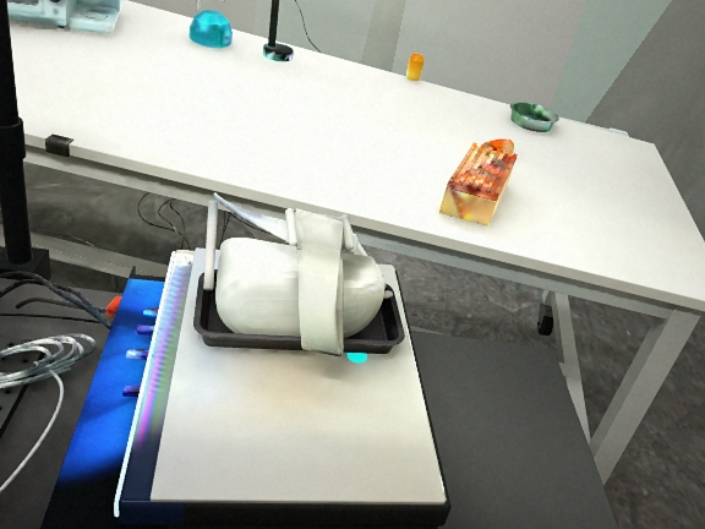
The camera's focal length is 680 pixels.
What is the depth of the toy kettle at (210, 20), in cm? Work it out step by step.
Actual size ≈ 9.6 cm
Edges: (192, 20), (228, 20)
Apparent size = 228 - 192 = 36 px
Distance from the camera = focal length · actual size / apparent size = 680 · 9.6 / 36 = 181.3 cm
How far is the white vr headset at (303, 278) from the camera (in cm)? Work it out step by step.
Actual size ≈ 22.0 cm
Edges: (205, 262), (392, 294)
Apparent size = √((392 - 205)² + (294 - 262)²) = 190 px
Distance from the camera = focal length · actual size / apparent size = 680 · 22.0 / 190 = 78.7 cm
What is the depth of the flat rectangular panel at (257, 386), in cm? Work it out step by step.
Actual size ≈ 31.7 cm
Edges: (123, 386), (424, 387)
Apparent size = √((424 - 123)² + (387 - 386)²) = 301 px
Distance from the camera = focal length · actual size / apparent size = 680 · 31.7 / 301 = 71.6 cm
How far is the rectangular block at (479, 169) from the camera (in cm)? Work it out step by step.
Actual size ≈ 10.1 cm
Edges: (459, 164), (507, 177)
Apparent size = √((507 - 459)² + (177 - 164)²) = 50 px
Distance from the camera = focal length · actual size / apparent size = 680 · 10.1 / 50 = 137.4 cm
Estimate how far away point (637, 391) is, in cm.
141.3
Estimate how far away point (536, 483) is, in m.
0.848
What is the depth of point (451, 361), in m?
1.003
